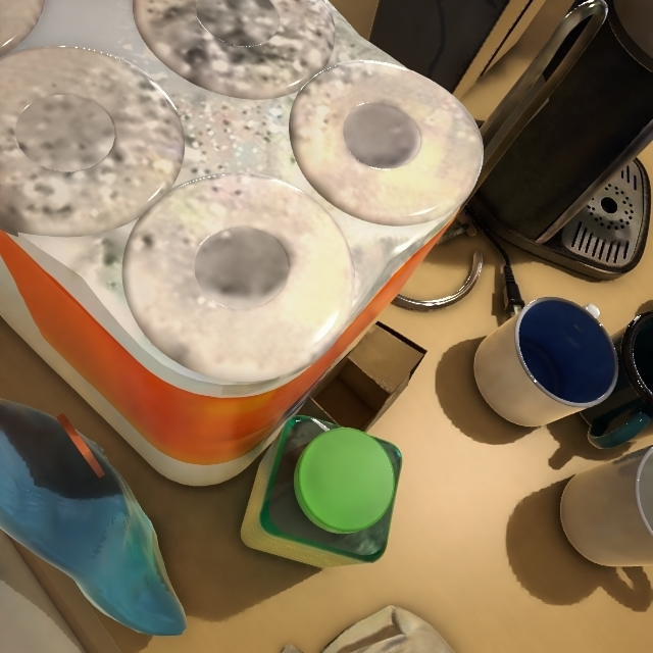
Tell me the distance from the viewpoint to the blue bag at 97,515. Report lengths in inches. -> 15.9in
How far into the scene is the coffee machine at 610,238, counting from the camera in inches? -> 27.7in
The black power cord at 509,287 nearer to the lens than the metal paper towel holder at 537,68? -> No
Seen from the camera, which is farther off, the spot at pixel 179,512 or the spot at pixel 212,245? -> The spot at pixel 179,512
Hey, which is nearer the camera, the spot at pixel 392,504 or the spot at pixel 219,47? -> The spot at pixel 219,47
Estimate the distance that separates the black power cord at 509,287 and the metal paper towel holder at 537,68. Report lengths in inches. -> 10.5in
